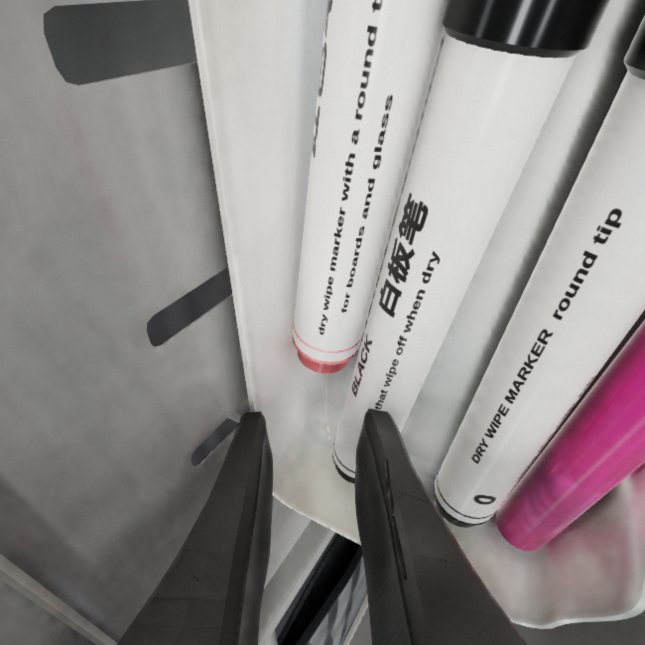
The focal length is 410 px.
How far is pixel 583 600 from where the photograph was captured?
0.089 metres

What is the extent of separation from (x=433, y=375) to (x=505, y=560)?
57 mm

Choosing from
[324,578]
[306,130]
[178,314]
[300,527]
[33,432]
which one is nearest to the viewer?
[33,432]

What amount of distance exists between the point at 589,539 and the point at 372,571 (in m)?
0.054

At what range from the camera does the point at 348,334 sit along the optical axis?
8.9cm

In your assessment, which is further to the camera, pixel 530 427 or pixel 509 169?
pixel 530 427

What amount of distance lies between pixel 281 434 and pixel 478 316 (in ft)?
0.209

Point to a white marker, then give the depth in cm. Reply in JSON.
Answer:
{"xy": [427, 282], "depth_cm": 7.0}

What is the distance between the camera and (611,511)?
95 millimetres

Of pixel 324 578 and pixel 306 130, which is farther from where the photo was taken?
pixel 324 578

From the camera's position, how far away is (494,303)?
8.5 centimetres

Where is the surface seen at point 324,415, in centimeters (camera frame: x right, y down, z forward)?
(0.1, 3.1, 13.5)

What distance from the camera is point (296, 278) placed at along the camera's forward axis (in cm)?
9.2

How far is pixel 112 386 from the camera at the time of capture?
6.4 cm

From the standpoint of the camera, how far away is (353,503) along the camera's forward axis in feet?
0.405

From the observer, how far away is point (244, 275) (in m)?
0.074

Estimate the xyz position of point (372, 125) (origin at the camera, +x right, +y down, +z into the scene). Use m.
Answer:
(0.007, -0.028, 0.059)

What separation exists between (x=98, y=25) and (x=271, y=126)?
36.9 centimetres
